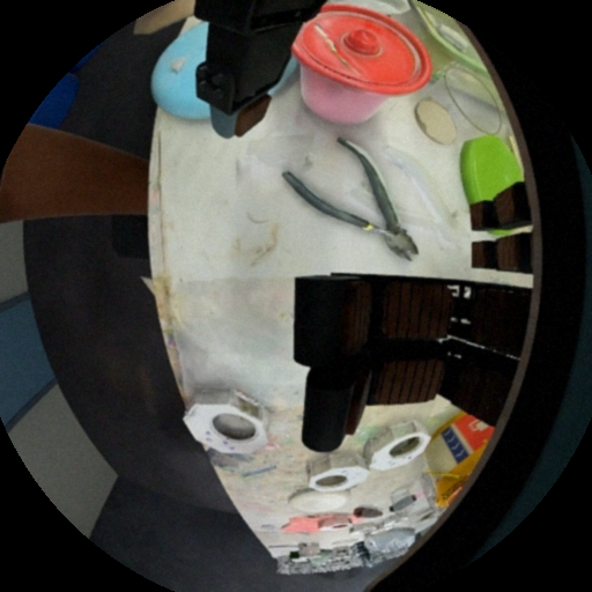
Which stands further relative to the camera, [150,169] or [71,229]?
[71,229]

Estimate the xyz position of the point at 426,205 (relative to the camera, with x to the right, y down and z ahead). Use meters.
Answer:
(0.150, -0.105, 0.209)

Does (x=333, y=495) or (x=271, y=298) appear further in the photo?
(x=333, y=495)

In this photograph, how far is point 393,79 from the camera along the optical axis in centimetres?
9.3

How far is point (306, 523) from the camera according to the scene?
48.6 cm

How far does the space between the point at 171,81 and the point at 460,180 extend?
0.366 meters

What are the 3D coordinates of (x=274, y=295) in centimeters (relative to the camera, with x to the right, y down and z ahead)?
(-2.3, -0.1, 23.7)

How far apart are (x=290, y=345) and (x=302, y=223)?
0.453 feet

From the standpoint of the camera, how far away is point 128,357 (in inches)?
43.72

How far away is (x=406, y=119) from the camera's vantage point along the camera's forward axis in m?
0.176

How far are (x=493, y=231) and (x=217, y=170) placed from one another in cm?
35.4

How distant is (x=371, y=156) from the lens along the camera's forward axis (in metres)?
0.193

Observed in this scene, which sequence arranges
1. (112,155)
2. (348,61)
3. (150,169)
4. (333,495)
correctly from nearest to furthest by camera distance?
1. (348,61)
2. (150,169)
3. (112,155)
4. (333,495)

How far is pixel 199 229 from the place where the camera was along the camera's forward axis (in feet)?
0.698

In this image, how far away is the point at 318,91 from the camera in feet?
0.429

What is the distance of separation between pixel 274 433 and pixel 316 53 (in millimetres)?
453

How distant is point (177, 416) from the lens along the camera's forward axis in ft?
4.149
